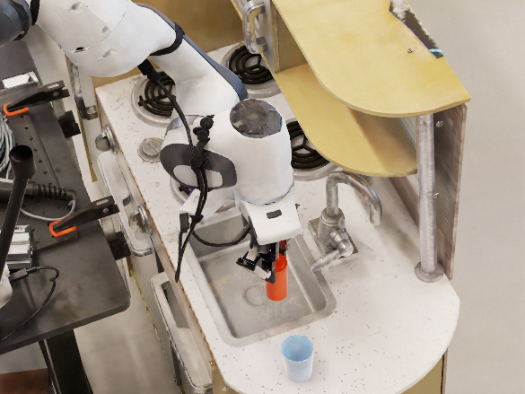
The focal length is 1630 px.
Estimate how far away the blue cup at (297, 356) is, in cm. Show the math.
Real size ~ 7.4 cm
Edges: (297, 334), (297, 383)
Apparent size = 383 - 334 = 49 px
Depth = focal length * real size / apparent size = 1630 * 7.4 / 49 = 246.2 cm
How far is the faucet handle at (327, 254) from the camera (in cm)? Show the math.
Real size ~ 6.9 cm
Edges: (311, 264), (349, 241)
Apparent size = sqrt((349 - 311)**2 + (264 - 241)**2) = 44 px
Depth = focal length * real size / apparent size = 1630 * 6.9 / 44 = 255.6 cm
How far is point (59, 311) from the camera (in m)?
2.379
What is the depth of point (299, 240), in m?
2.593
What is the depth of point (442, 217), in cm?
244.7
